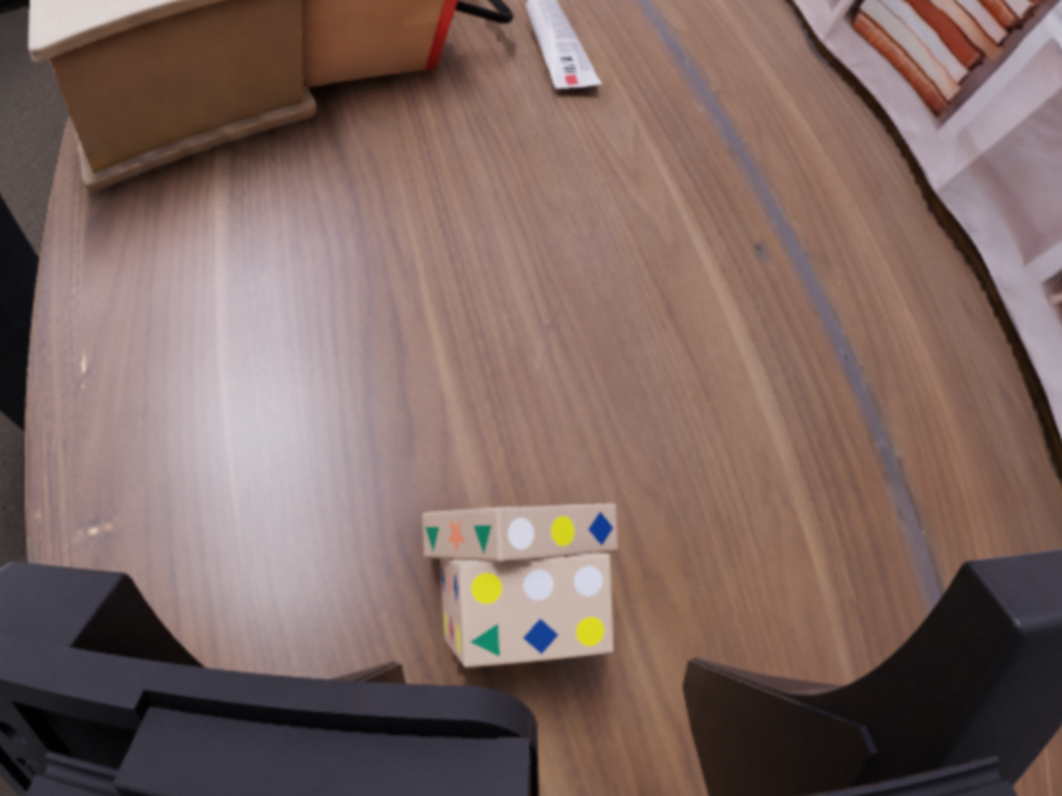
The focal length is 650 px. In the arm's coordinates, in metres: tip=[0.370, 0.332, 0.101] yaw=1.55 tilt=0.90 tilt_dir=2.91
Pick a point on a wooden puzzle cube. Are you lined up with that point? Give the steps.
Wooden puzzle cube: at (493, 595)
Going straight down, the gripper lands at: (473, 675)
Offset right in the picture ≈ -0.002 m
Offset up in the picture ≈ 0.028 m
Picture right, in the arm's axes = (cos(yaw), sin(yaw)) = (cos(1.55), sin(1.55)) = (0.021, 1.000)
Picture up, in the arm's axes = (-sin(yaw), cos(yaw)) = (-1.000, 0.021)
Move = offset right × picture right + offset up × picture up = -0.002 × (0.021, 1.000) + 0.028 × (-1.000, 0.021) = (-0.028, -0.001) m
Goal = tip + move = (0.370, 0.332) + (-0.028, -0.001) = (0.342, 0.331) m
Length of the move = √((-0.028)² + (-0.001)²) = 0.028 m
Lined up (within 0.02 m)? 0.028 ≥ 0.02, so no
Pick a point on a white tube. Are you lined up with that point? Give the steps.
White tube: at (566, 58)
Going straight down, the gripper lands at: (473, 675)
Offset right in the picture ≈ 0.053 m
Offset up in the picture ≈ 0.398 m
Picture right, in the arm's axes = (cos(yaw), sin(yaw)) = (cos(1.55), sin(1.55)) = (0.021, 1.000)
Picture up, in the arm's axes = (-sin(yaw), cos(yaw)) = (-1.000, 0.021)
Move = offset right × picture right + offset up × picture up = 0.053 × (0.021, 1.000) + 0.398 × (-1.000, 0.021) = (-0.397, 0.061) m
Goal = tip + move = (0.370, 0.332) + (-0.397, 0.061) = (-0.027, 0.393) m
Length of the move = √((-0.397)² + 0.061²) = 0.402 m
Lined up (within 0.02 m)? 0.402 ≥ 0.02, so no
